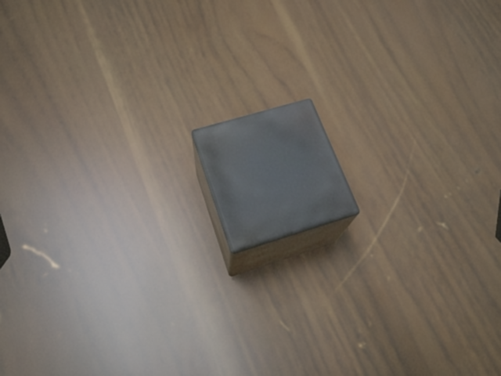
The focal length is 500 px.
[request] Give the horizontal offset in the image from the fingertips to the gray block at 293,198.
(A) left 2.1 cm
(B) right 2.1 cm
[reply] B
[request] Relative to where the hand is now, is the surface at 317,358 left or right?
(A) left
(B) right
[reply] B
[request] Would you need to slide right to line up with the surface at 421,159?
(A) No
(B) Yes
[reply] B
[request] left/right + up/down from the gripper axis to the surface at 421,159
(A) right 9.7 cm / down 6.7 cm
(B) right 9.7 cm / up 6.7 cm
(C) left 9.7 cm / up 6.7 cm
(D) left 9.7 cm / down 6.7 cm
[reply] A
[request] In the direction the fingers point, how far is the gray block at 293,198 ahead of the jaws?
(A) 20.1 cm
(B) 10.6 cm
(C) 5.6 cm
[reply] B
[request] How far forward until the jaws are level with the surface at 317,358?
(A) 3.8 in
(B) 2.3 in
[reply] A
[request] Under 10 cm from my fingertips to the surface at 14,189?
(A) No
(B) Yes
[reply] A
